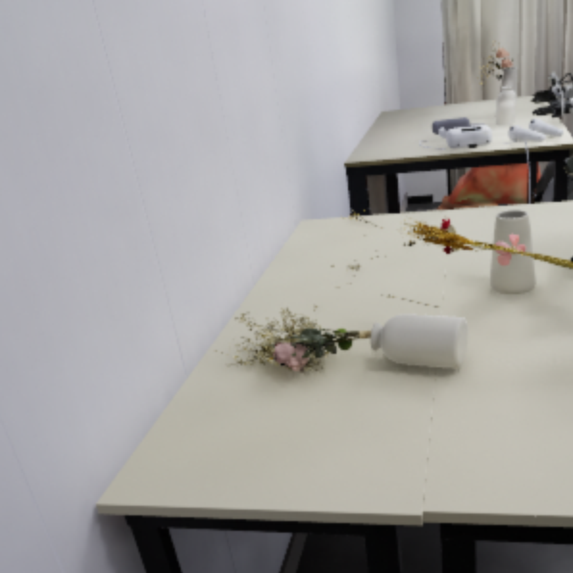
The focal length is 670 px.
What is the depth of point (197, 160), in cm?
116.8
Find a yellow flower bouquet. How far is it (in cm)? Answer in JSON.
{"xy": [447, 237], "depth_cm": 102.9}
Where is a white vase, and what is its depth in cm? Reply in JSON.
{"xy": [425, 339], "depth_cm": 98.5}
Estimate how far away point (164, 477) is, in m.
0.865
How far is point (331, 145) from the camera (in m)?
2.261
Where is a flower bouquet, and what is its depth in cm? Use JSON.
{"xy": [302, 343], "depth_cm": 104.7}
